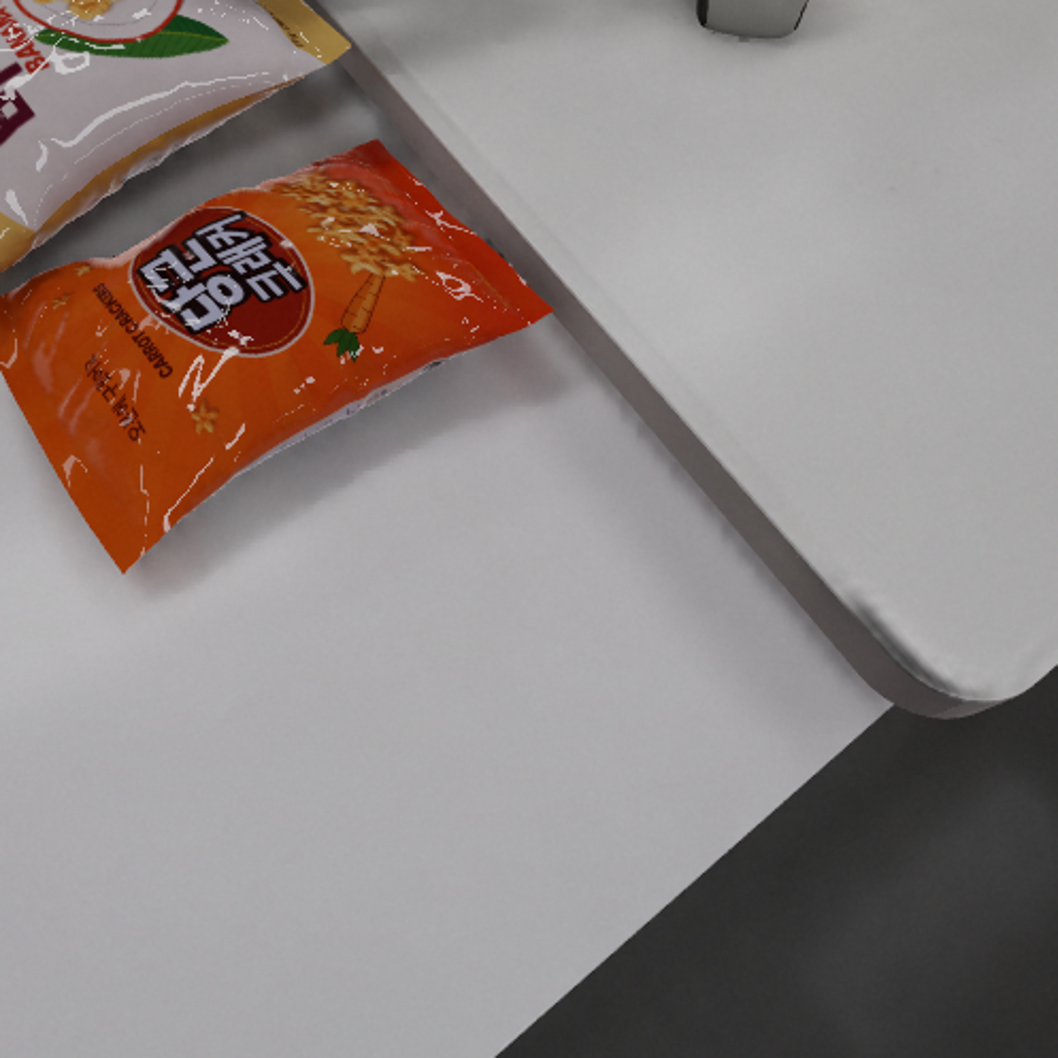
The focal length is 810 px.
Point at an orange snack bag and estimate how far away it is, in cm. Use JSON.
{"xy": [265, 348], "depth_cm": 33.4}
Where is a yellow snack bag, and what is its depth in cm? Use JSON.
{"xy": [101, 84], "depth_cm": 36.3}
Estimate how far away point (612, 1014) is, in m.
0.88
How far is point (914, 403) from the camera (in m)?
0.36
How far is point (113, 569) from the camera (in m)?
0.33
